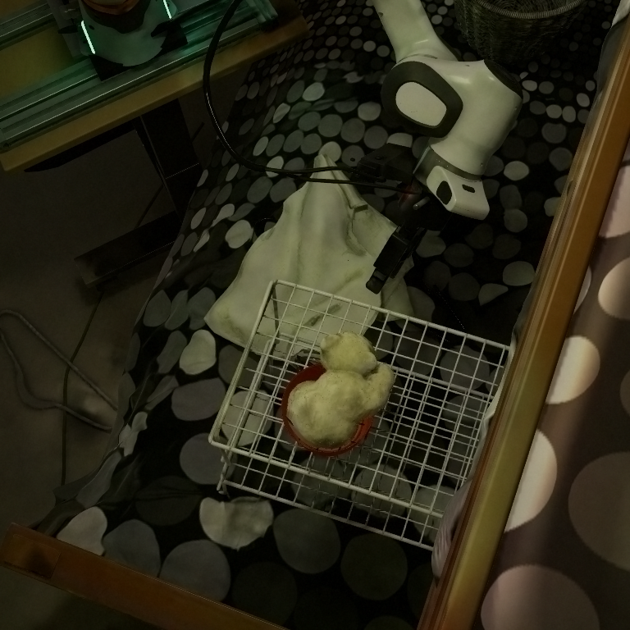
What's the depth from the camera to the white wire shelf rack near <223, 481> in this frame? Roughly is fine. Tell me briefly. 157 cm, roughly.
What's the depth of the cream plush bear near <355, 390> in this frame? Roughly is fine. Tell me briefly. 131 cm, roughly.
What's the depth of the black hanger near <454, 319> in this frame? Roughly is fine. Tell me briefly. 180 cm, roughly.
